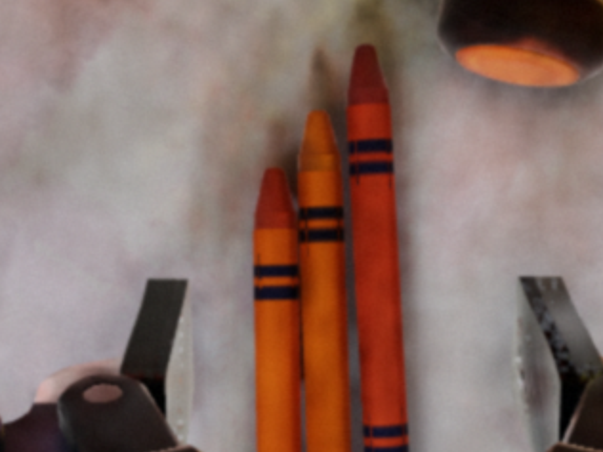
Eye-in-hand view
the orange crayon near column 334, row 435 distance to camera: 22.1 cm
camera depth of the red crayon near column 380, row 370: 22.1 cm
the surface at column 523, row 46 depth estimate: 20.6 cm
depth at the surface at column 292, row 302: 22.3 cm
camera depth of the surface at column 443, row 395: 22.9 cm
the surface at column 373, row 92 observed depth: 22.3 cm
lens-to-surface at column 157, row 208 distance: 23.0 cm
